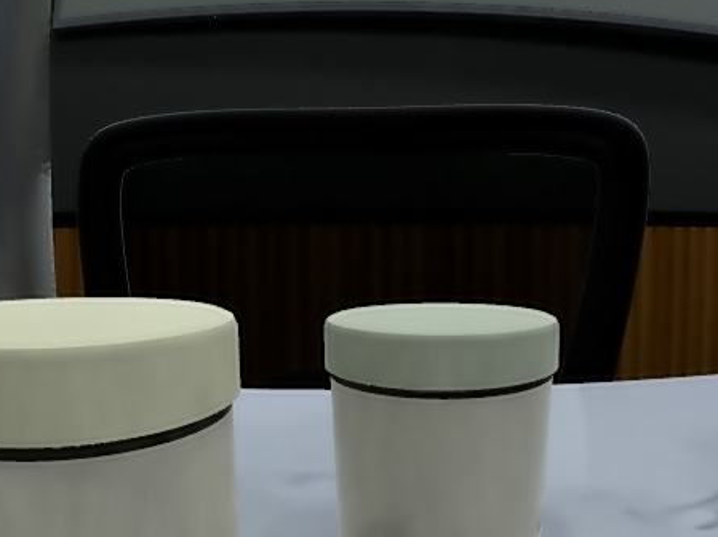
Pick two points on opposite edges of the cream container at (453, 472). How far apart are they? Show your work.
Actual span ~ 4.5 cm
Edge pixels: (334, 459), (546, 459)
Apparent span = 546 - 334 = 212 px
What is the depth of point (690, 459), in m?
0.217
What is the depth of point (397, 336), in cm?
12.1
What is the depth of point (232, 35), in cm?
117.3
